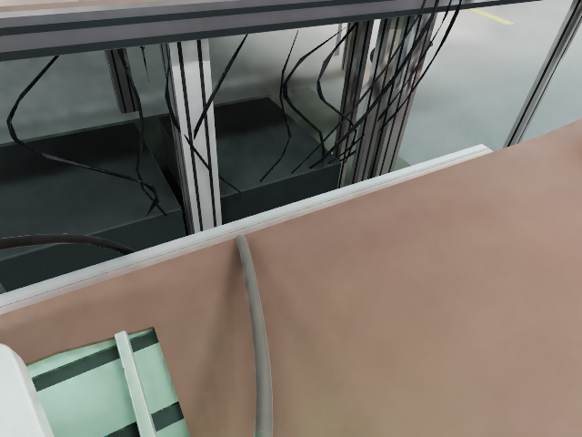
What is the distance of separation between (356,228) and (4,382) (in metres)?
0.193

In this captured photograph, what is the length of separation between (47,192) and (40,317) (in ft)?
3.368

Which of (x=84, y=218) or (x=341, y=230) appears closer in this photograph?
(x=341, y=230)

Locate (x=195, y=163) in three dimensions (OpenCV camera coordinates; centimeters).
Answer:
(-23.0, -13.3, 96.7)

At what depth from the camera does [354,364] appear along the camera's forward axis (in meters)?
0.188

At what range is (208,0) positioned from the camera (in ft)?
2.366

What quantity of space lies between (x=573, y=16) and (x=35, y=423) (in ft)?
5.711

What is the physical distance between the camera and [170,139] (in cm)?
132.9

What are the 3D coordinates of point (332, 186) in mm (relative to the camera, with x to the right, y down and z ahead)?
(136, -106, 1312)

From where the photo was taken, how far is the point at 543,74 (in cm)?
146.2

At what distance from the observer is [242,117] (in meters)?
1.440

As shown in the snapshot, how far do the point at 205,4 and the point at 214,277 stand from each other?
65.0 centimetres

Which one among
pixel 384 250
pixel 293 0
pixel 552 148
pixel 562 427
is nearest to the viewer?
pixel 562 427

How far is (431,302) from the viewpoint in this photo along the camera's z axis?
0.217m

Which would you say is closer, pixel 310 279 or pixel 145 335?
pixel 145 335

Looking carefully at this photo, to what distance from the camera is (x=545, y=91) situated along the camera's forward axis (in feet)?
4.931

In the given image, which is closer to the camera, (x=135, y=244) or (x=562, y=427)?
(x=562, y=427)

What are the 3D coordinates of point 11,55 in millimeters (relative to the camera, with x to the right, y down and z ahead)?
(-432, -252, 615)

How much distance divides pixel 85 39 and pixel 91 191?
1.721 ft

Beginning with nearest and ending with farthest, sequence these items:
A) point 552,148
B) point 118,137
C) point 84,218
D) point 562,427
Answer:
point 562,427
point 552,148
point 84,218
point 118,137

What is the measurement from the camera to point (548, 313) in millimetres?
217

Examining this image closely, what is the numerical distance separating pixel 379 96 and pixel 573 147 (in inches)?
31.02

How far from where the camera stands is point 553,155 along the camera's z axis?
0.341 m
